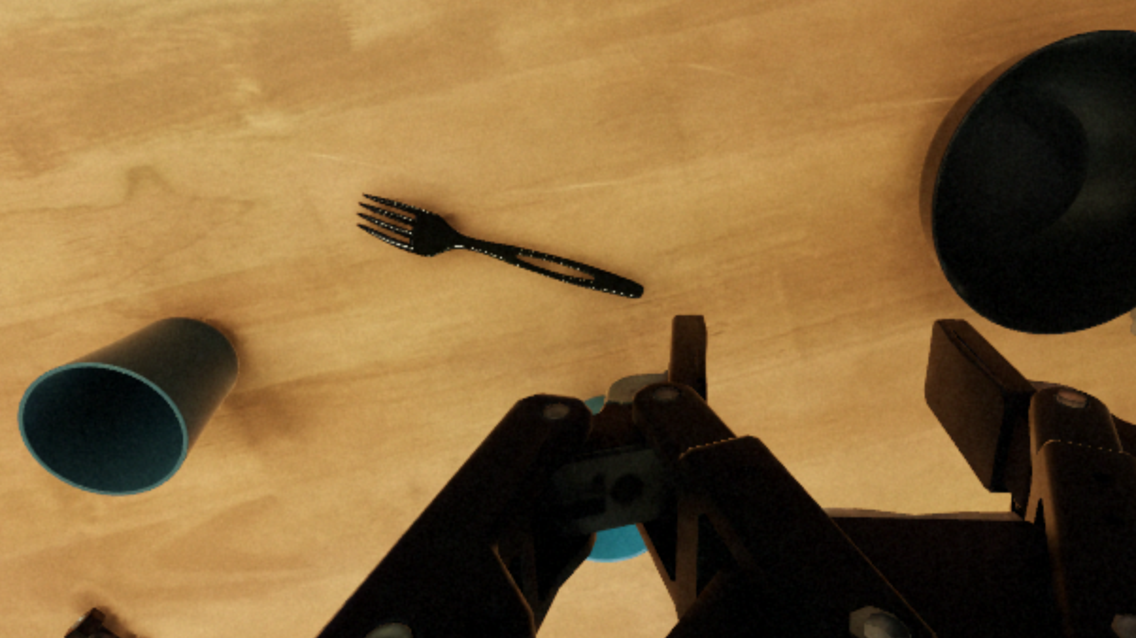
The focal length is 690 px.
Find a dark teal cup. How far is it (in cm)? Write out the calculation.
Location: (114, 431)
Opposite edges: (105, 345), (168, 479)
Size in the image = sqrt((168 - 105)^2 + (479 - 345)^2) = 148 px
Real size ≈ 7.6 cm
Distance from the camera = focal length * real size / size in the image = 690 * 7.6 / 148 = 35.4 cm
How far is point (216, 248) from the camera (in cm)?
40.9
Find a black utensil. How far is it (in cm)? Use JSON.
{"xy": [438, 236], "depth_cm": 40.7}
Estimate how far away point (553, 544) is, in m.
0.12
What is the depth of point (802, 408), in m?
0.49
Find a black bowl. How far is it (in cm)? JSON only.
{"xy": [1040, 208], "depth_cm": 45.2}
